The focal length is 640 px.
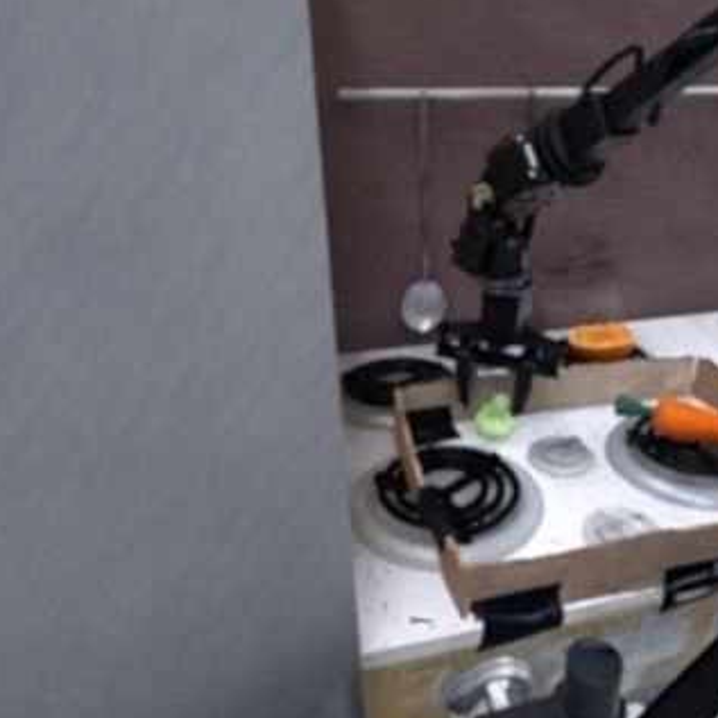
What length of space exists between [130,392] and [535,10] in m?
0.54

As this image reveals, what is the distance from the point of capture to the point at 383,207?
25.03 inches

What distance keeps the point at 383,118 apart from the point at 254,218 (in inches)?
16.58

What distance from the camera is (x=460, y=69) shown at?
0.59 m

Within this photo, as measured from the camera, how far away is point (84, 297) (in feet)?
0.76

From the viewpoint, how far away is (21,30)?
197 millimetres

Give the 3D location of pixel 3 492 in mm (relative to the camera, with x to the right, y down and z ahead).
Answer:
(-123, 47, 259)

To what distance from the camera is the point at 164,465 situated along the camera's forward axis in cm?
26.2

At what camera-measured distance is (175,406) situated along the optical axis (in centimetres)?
25.2

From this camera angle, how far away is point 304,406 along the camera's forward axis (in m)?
0.26

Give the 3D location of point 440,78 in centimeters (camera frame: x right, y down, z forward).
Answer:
(8.6, -26.9, 59.0)

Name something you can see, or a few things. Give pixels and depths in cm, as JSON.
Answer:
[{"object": "carrot", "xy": [694, 422], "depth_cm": 44.9}]

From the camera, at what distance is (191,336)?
0.792 feet
